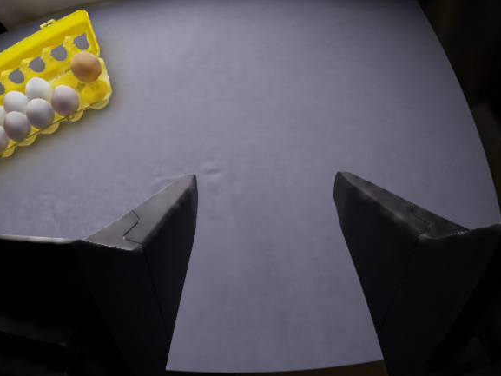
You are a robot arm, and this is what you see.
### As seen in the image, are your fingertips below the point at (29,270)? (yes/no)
No.

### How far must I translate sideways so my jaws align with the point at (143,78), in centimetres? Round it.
About 15 centimetres to the left.

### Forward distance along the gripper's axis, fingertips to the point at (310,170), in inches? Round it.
It's 10 inches.

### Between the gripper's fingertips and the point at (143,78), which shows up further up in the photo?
In the photo, the point at (143,78) appears further up.

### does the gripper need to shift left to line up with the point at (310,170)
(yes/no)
No

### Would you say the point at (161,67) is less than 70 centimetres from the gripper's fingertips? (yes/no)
Yes

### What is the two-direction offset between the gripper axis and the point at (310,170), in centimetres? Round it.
Shift 8 centimetres to the right and 11 centimetres down.

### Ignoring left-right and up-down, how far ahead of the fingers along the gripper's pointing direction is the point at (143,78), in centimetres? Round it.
37 centimetres along the approach axis.

